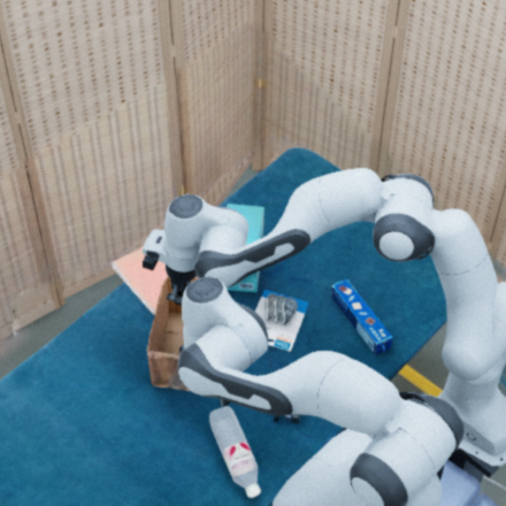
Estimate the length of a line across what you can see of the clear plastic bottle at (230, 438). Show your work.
Physical size: about 19.6 cm
Edge pixels: (218, 409), (250, 485)
Size in pixels = sqrt((250 - 218)^2 + (485 - 409)^2) = 82 px
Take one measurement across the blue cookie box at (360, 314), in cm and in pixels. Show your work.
Physical size: about 22.1 cm
Edge pixels: (336, 283), (387, 350)
Size in pixels = sqrt((387 - 336)^2 + (350 - 283)^2) = 84 px
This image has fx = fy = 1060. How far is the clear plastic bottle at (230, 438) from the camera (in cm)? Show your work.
Depth = focal length * physical size / size in pixels = 1060 * 19.6 / 82 = 253.4 cm
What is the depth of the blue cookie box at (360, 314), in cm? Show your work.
Depth = focal length * physical size / size in pixels = 1060 * 22.1 / 84 = 278.9 cm
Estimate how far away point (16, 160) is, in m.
3.035
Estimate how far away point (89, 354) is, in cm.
261.7
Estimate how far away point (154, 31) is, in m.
3.053
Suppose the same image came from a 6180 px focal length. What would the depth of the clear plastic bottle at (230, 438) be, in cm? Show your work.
Depth = focal length * physical size / size in pixels = 6180 * 19.6 / 82 = 1477.2 cm
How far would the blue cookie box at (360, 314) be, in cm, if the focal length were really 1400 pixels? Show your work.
Depth = focal length * physical size / size in pixels = 1400 * 22.1 / 84 = 368.3 cm
